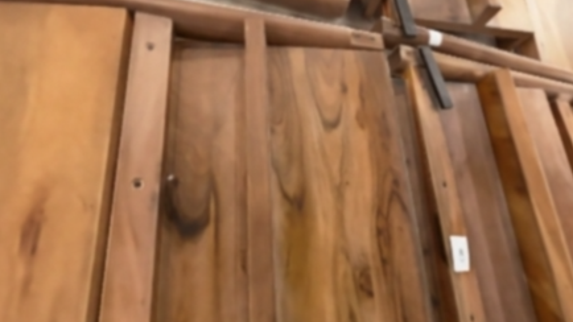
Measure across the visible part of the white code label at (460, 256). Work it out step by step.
True size: about 3.9 cm
Opposite edges: (458, 237), (462, 270)
Size in pixels = sqrt((462 - 458)^2 + (270 - 237)^2) = 33 px
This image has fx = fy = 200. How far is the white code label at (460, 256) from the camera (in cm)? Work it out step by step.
Distance = focal length * true size / size in pixels = 200 * 3.9 / 33 = 23.6 cm
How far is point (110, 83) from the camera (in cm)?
19.0
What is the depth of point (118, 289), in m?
0.16
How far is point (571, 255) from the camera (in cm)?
28.4
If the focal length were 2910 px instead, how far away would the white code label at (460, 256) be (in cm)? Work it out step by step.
Distance = focal length * true size / size in pixels = 2910 * 3.9 / 33 = 343.9 cm
